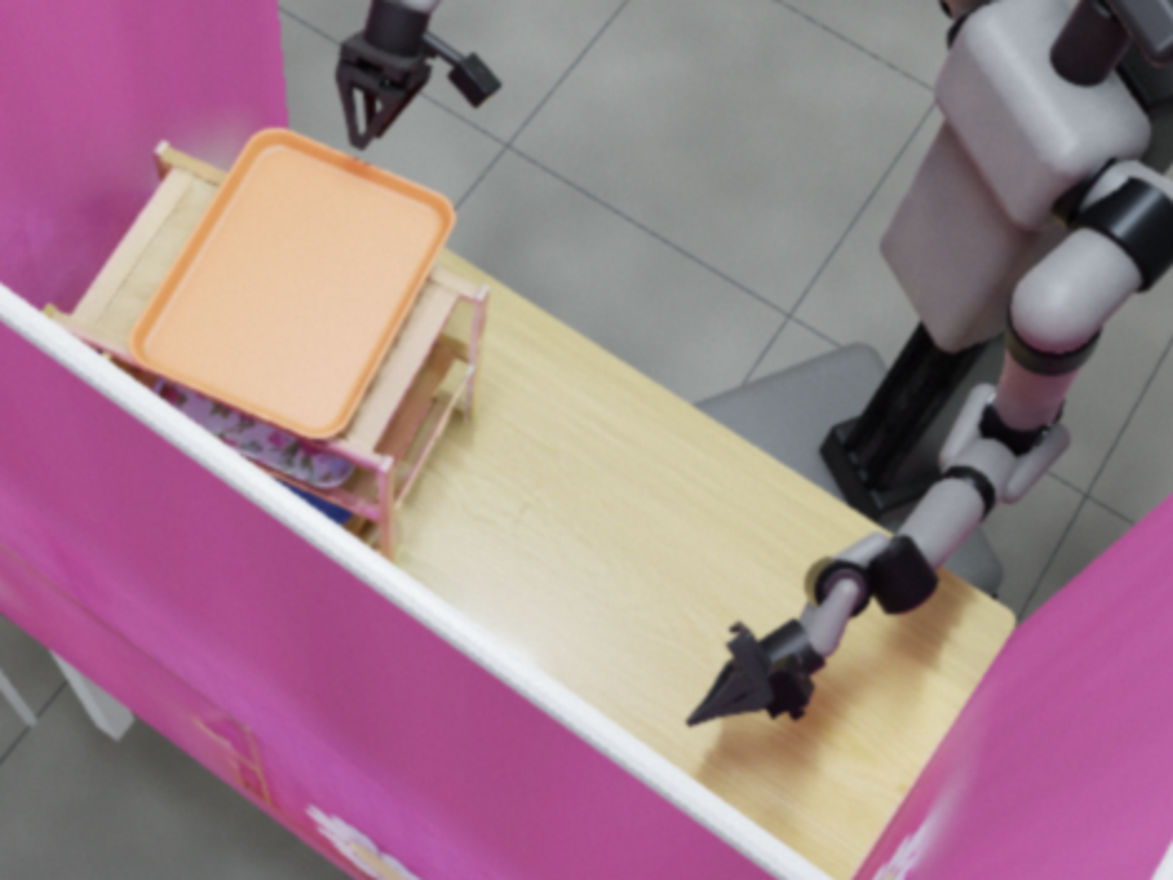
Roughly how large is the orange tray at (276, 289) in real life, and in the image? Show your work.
True size: about 22.3 cm
Edge pixels: (195, 228), (395, 335)
Size in the image = sqrt((395 - 195)^2 + (335 - 228)^2) = 227 px
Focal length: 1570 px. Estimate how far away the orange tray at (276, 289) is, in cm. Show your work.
Distance from the camera = focal length * true size / size in the image = 1570 * 22.3 / 227 = 154.2 cm
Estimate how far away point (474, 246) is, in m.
2.776
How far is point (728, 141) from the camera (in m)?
2.918
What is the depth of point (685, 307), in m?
2.775
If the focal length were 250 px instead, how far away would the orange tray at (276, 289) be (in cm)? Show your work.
Distance from the camera = focal length * true size / size in the image = 250 * 22.3 / 227 = 24.6 cm
